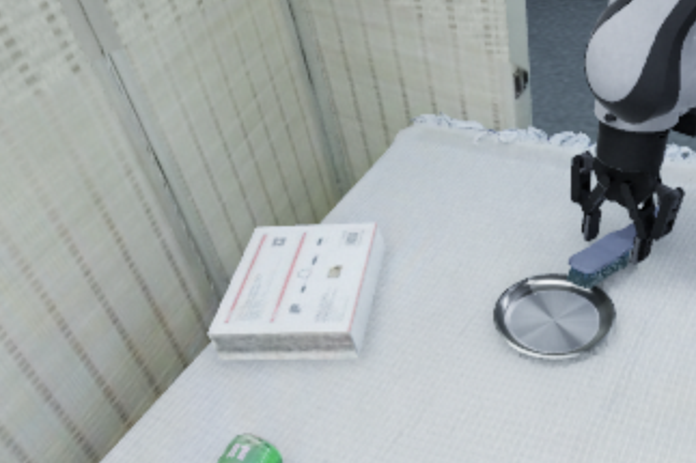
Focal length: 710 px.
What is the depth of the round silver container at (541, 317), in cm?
81.4
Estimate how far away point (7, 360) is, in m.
0.775
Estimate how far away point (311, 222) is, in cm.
144.2
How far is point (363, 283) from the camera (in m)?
0.850
